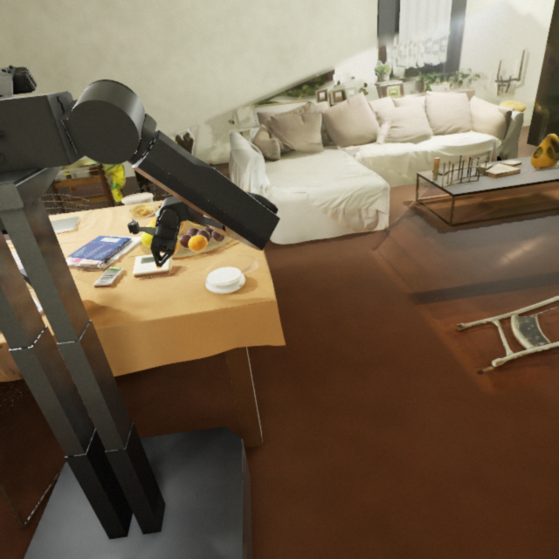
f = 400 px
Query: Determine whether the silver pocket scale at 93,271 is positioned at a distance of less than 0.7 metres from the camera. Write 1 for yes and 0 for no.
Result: 0
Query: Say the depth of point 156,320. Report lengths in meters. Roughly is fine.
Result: 1.2
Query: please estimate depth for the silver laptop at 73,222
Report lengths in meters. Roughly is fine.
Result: 2.0
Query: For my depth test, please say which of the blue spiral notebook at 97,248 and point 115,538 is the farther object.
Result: blue spiral notebook at 97,248
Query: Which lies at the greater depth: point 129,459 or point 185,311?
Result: point 185,311
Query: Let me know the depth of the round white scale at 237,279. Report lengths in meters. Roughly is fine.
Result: 1.3
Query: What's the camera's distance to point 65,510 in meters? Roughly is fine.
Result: 1.2
